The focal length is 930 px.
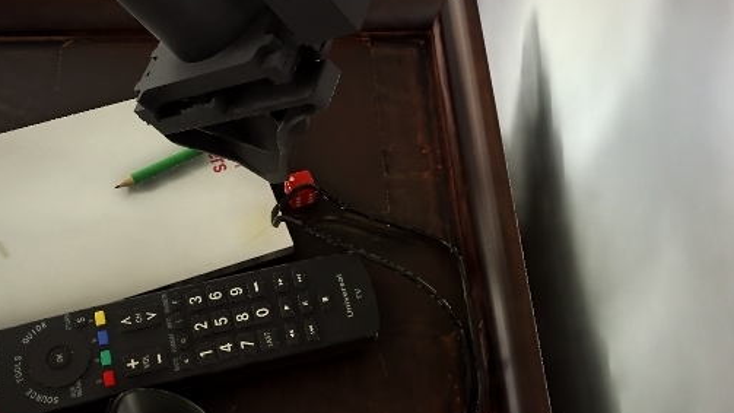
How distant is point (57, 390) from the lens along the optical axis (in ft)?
1.457

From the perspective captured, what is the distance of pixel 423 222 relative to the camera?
1.743ft

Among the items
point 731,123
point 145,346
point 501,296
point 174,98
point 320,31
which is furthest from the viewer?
point 501,296

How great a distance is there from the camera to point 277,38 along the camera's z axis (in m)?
0.378

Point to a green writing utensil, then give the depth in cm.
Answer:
[149,172], 51.5 cm

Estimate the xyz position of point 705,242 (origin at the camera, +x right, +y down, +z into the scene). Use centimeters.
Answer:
(13.7, 1.5, 38.0)

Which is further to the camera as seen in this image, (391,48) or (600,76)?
(391,48)

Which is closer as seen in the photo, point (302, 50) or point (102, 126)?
point (302, 50)

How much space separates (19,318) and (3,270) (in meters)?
0.030

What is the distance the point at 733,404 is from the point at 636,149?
0.134 m

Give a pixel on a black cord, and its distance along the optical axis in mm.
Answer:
[289,219], 432 mm

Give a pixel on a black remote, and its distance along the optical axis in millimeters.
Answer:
(244, 321), 465 millimeters

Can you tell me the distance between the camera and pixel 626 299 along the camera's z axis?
465mm

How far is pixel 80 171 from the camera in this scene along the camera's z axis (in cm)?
51.9

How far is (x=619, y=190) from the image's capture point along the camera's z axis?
18.49 inches

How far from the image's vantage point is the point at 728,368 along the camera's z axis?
0.364 meters

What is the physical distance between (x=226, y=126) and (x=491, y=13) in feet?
1.121

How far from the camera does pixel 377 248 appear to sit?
52.1 centimetres

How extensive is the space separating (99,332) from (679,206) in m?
0.278

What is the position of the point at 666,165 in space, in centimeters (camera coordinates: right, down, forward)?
(13.2, -1.8, 41.4)
